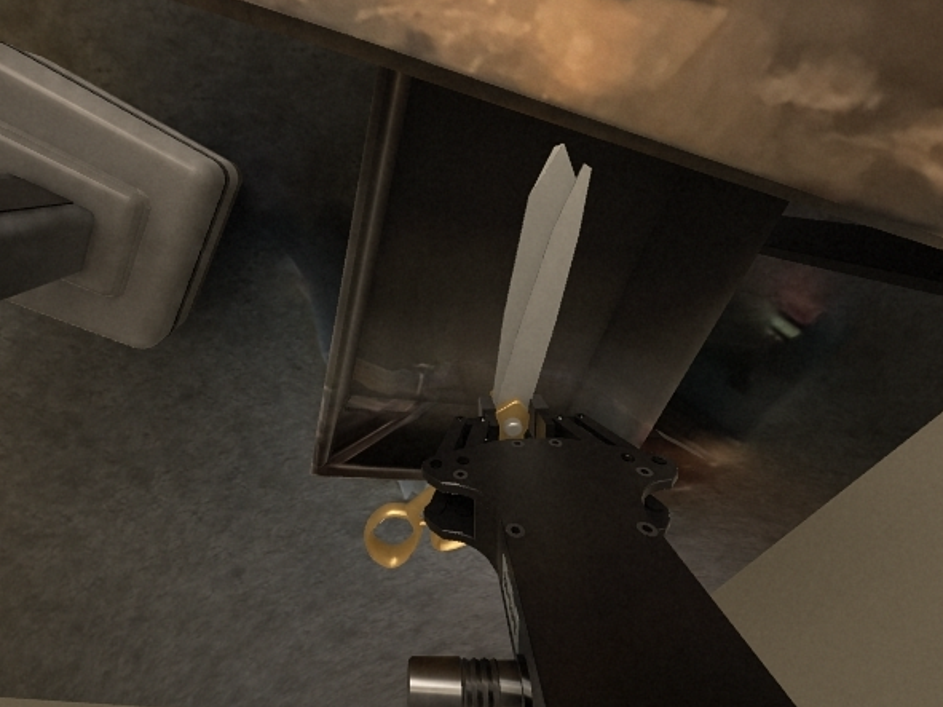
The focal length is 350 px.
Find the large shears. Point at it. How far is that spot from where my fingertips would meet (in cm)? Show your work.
Where the fingertips would meet: pixel (509, 409), depth ≈ 19.7 cm
Large shears: pixel (551, 209), depth ≈ 14.7 cm
Forward = object depth − fingertip depth = 14.7 − 19.7 = -5.0 cm
Right of the fingertips ≈ 0.6 cm
Down from the fingertips ≈ -9.3 cm
Straight-line distance = √(forward² + right² + down²) = √((-5.0)² + 0.6² + (-9.3)²) = 10.6 cm
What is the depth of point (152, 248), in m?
0.853
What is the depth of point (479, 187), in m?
0.332
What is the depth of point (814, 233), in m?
0.585
